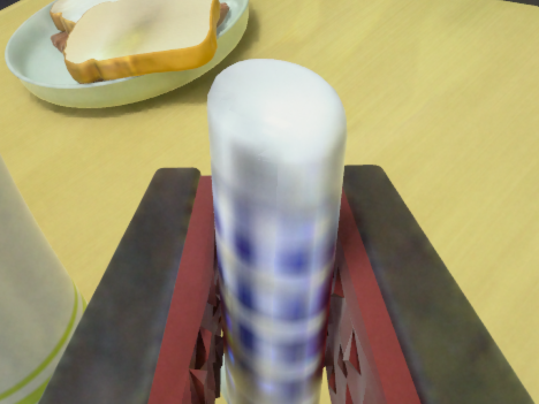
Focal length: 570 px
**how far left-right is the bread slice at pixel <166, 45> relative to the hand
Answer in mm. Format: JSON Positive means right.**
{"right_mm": -61}

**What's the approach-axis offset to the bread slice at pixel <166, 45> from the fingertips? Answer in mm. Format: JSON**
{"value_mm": 326}

